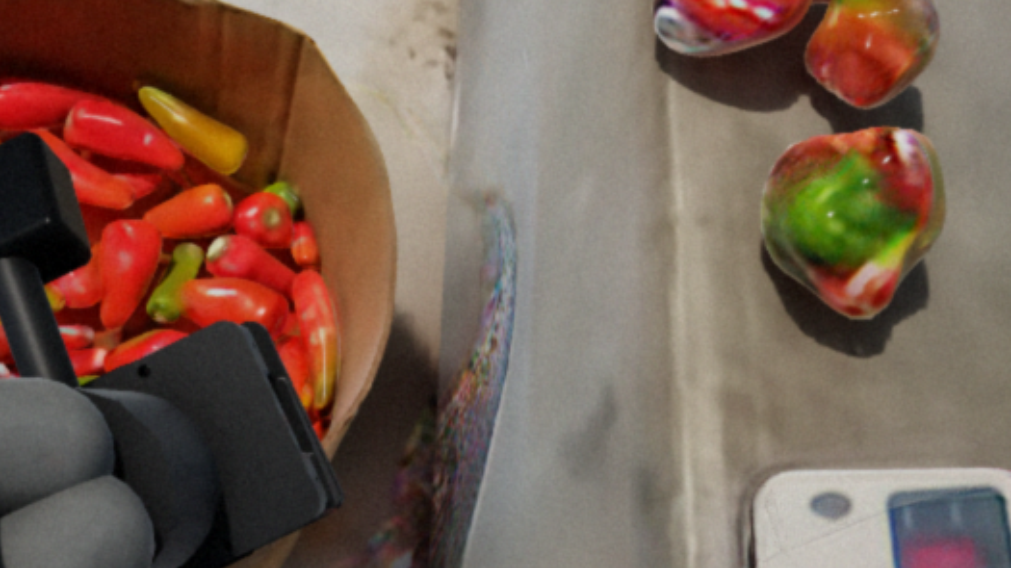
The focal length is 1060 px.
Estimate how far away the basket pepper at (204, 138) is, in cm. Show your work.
Physical size ≈ 7.7 cm
Edge pixels: (142, 105), (244, 160)
Size in the image = √((244 - 142)² + (160 - 105)²) = 116 px
Distance = focal length × physical size / size in the image = 1060 × 7.7 / 116 = 70.4 cm
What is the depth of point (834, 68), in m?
0.464
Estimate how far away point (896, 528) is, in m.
0.338
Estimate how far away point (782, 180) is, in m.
0.413
